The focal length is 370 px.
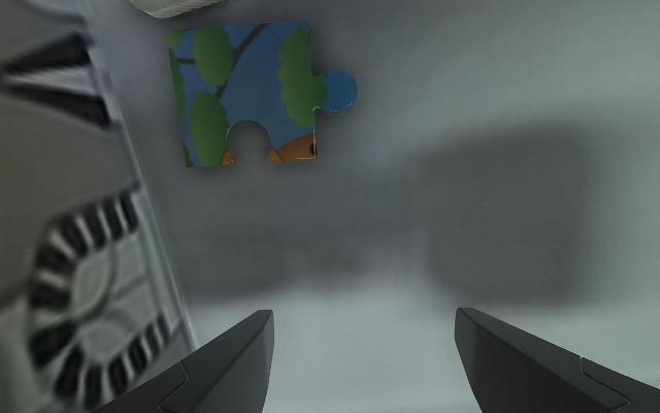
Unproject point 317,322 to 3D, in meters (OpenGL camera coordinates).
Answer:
(-0.005, -0.042, -0.135)

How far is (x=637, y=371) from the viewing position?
0.14m

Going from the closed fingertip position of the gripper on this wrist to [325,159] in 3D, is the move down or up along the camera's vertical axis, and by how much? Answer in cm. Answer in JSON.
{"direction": "up", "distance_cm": 4.9}

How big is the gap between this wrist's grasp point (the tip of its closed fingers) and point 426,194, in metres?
0.05

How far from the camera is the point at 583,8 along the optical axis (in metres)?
0.11

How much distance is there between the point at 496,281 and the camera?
0.13 metres

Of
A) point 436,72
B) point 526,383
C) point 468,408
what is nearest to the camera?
point 526,383

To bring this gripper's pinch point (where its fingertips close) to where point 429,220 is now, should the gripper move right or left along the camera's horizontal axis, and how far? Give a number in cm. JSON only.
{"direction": "right", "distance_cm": 2.3}

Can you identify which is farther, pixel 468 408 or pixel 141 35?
pixel 468 408

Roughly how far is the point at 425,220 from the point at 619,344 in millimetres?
84

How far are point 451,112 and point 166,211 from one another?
0.323 ft

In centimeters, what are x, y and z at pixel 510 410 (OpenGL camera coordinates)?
(3.7, -4.2, -7.7)

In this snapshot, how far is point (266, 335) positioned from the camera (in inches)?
3.66

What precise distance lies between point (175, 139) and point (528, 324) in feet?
0.45

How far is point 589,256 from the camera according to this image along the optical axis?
0.413 feet

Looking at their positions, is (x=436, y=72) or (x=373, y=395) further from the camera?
(x=373, y=395)

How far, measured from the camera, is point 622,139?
0.382 ft

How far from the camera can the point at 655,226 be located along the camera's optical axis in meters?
0.12

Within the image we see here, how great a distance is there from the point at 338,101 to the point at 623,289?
0.12m

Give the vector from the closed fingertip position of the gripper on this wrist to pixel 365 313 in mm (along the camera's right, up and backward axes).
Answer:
(3, -4, -27)

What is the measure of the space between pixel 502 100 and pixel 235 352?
0.10 m

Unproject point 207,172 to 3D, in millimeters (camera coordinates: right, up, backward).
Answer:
(-40, 11, -123)

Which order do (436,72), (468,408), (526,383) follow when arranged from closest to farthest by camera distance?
1. (526,383)
2. (436,72)
3. (468,408)

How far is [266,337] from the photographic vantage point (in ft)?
0.30

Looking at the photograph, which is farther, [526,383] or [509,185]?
[509,185]

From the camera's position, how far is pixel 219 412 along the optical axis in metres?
0.07

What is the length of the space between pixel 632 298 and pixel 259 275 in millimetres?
129
